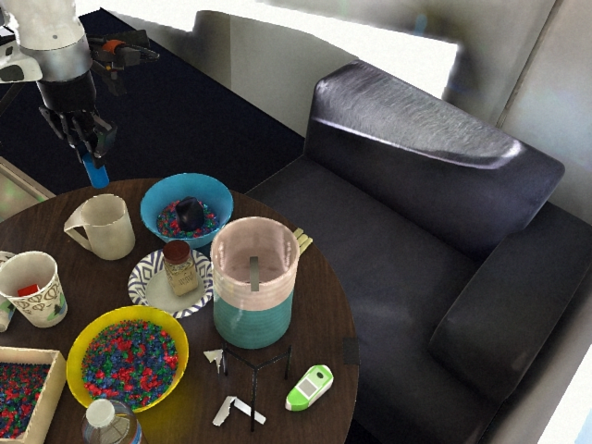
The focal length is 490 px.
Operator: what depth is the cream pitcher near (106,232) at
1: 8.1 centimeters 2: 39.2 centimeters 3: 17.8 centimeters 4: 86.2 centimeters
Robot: 4
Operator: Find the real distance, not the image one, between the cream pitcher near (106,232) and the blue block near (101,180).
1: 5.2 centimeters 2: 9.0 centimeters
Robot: 2
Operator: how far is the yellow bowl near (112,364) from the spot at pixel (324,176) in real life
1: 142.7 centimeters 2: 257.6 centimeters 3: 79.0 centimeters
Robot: 1
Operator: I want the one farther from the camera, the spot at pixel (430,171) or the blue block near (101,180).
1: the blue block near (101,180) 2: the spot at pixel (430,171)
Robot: 2
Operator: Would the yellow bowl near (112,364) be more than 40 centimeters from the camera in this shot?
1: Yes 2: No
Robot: 1
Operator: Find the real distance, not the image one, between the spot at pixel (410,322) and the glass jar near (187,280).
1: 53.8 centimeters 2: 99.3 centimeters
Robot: 2
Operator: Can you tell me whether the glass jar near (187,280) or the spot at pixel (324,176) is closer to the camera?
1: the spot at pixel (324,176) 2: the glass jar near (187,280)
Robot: 2
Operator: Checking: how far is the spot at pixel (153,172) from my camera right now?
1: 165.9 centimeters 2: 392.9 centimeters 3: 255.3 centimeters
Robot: 3
